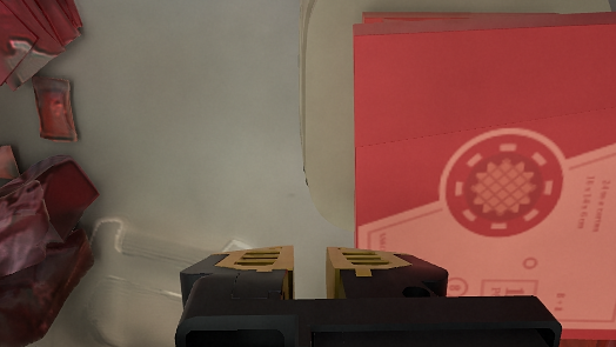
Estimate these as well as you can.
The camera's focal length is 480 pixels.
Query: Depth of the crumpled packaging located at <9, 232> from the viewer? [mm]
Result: 647
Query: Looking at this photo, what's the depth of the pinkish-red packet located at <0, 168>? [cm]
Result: 74.4
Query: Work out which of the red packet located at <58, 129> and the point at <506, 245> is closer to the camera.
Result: point at <506, 245>
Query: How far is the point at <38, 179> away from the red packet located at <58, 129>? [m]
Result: 0.084
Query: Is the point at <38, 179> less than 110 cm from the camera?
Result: yes
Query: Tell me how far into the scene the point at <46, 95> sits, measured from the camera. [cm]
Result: 69.7
